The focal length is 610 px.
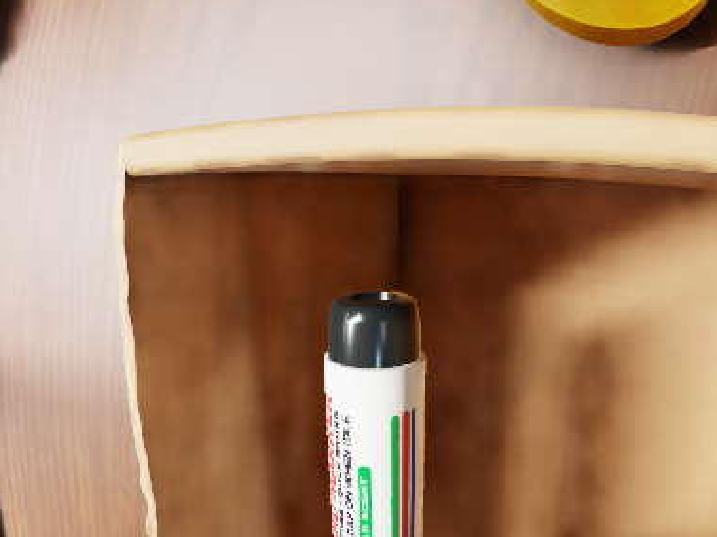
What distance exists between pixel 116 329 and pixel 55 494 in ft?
0.34

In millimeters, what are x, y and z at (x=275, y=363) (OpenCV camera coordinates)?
(-16, 18, 114)

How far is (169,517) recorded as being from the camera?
86 millimetres

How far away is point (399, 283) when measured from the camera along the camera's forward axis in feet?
0.55

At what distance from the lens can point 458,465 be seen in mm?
169

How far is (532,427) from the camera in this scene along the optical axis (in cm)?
15.9

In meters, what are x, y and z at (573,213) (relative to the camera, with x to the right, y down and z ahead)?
(0.054, -0.015, 0.148)

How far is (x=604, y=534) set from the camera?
0.504ft

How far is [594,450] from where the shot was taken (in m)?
0.15

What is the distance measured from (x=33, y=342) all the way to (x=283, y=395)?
176 mm

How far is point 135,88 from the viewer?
198 mm

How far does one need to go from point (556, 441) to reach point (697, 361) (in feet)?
0.14

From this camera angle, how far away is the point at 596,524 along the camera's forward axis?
0.15 metres

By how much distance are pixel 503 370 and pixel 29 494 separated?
0.24 meters

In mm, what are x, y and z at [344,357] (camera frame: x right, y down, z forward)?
(-2, 13, 87)

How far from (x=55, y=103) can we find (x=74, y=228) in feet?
0.17

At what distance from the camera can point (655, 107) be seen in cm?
13.8

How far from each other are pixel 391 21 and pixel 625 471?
0.14m
